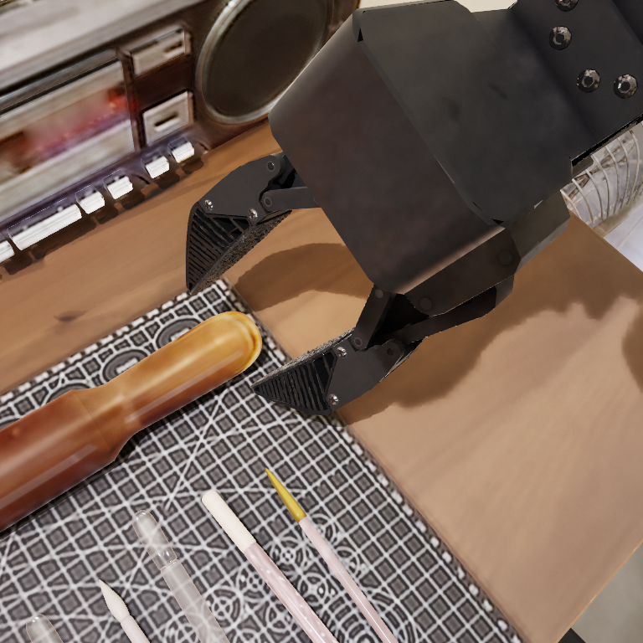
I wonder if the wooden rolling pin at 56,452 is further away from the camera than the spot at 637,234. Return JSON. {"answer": false}
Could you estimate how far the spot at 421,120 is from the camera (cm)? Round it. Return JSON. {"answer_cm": 12}
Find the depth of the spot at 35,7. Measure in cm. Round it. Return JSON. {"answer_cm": 33}
